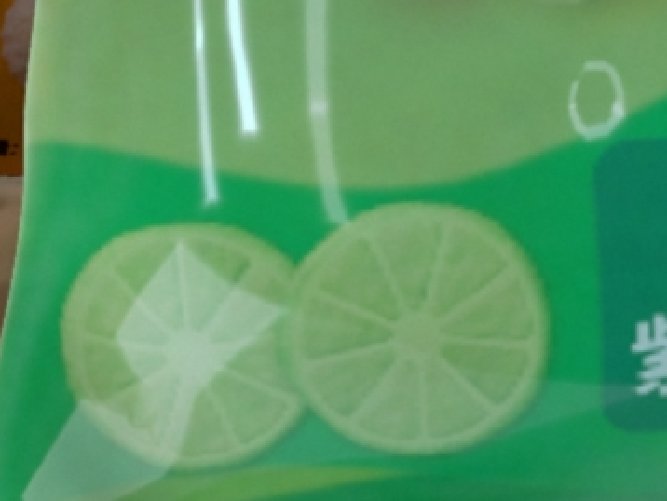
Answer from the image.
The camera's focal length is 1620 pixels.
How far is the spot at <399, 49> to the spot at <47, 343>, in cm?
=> 4.5 centimeters
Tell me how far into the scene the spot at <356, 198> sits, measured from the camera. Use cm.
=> 15.1 centimeters
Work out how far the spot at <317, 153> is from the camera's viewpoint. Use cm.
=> 15.0 centimeters
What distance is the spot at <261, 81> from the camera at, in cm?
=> 14.9 centimeters
